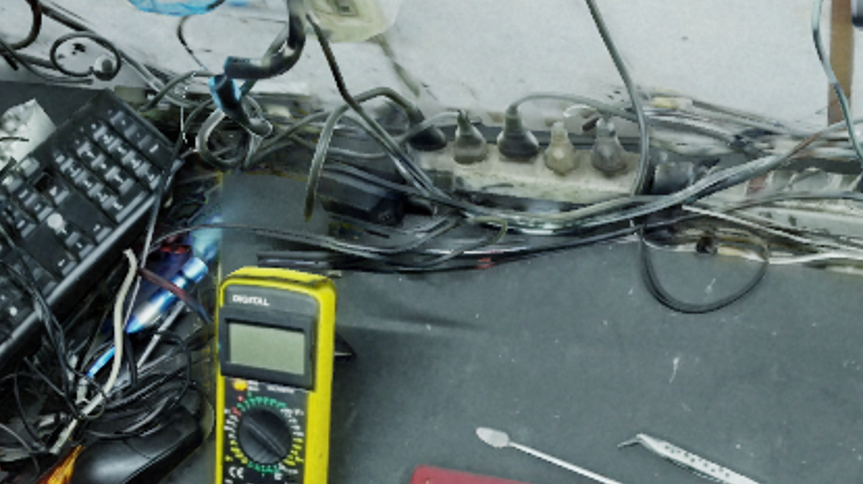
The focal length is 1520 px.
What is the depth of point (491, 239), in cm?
127.4
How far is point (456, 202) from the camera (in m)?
1.327
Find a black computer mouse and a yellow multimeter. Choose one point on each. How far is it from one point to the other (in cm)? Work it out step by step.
Black computer mouse: pixel (100, 466), depth: about 123.0 cm
Yellow multimeter: pixel (290, 482), depth: about 119.8 cm
Difference in the image plane: about 16.0 cm
Depth difference = 123.0 - 119.8 = 3.2 cm
Straight-line distance = sqrt(difference in the image plane^2 + depth difference^2) = sqrt(16.0^2 + 3.2^2) = 16.3 cm
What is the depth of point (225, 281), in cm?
118.0
